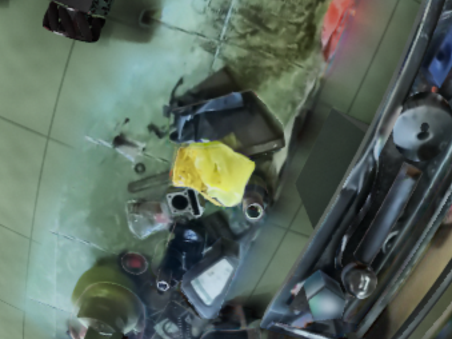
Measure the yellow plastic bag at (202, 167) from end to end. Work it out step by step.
Real size ≈ 19.5 cm
Endpoints: (177, 155), (243, 186)
Apparent size = √((243 − 177)² + (186 − 155)²) = 73 px
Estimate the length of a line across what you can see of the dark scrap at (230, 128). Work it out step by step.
Real size ≈ 27.6 cm
Endpoints: (174, 143), (275, 117)
Apparent size = √((275 − 174)² + (143 − 117)²) = 104 px
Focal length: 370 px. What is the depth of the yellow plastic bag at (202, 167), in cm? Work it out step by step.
Depth = focal length × real size / apparent size = 370 × 19.5 / 73 = 98.8 cm
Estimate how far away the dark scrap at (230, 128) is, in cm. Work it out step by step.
Depth = focal length × real size / apparent size = 370 × 27.6 / 104 = 98.2 cm
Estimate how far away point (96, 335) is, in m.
1.004
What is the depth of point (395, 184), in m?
0.476
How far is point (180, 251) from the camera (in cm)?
109.4
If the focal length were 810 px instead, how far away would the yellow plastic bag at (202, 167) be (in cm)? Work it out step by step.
Depth = focal length × real size / apparent size = 810 × 19.5 / 73 = 216.4 cm
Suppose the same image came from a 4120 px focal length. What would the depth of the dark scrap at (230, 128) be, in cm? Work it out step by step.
Depth = focal length × real size / apparent size = 4120 × 27.6 / 104 = 1093.4 cm
